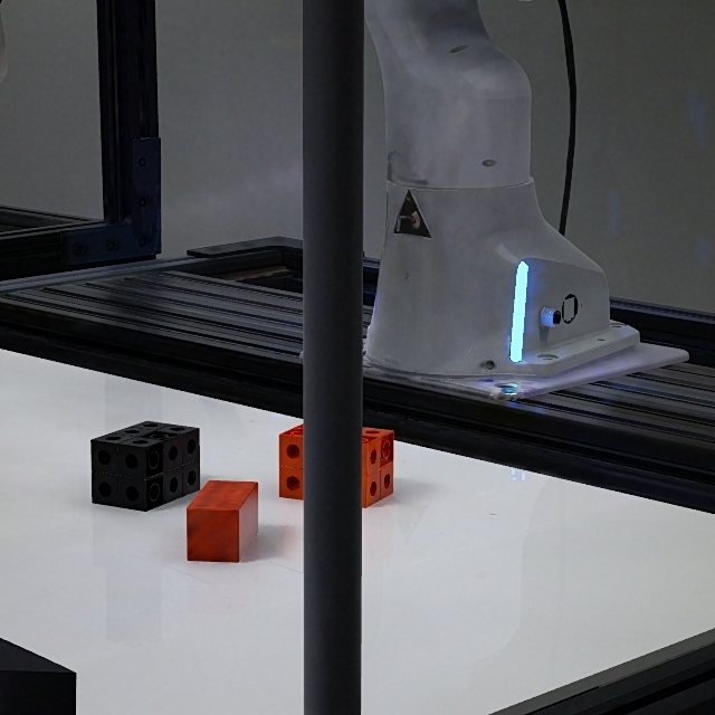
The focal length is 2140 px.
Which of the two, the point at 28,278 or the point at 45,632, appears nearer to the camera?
the point at 45,632

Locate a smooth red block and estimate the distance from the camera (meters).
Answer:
[216,506], 1.129 meters

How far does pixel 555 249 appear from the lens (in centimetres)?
164.5

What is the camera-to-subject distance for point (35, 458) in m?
1.351

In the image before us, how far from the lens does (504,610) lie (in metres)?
1.052

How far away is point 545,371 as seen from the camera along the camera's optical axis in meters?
1.601

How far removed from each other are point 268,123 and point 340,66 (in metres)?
1.867

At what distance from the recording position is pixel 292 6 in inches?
100.34

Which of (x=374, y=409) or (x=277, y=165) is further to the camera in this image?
(x=277, y=165)

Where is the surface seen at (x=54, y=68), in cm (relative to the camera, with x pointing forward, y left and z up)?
(289.0, 41.0, 39.0)

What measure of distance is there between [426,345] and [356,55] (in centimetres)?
85.9

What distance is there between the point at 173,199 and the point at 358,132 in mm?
2010

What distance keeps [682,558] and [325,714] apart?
39.2 cm

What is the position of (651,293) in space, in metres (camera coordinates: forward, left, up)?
(2.229, -0.307, 0.067)

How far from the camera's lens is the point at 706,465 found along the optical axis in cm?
141.6

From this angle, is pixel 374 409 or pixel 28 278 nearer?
pixel 374 409

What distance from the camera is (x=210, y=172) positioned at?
8.836ft

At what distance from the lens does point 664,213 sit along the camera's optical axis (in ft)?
7.230
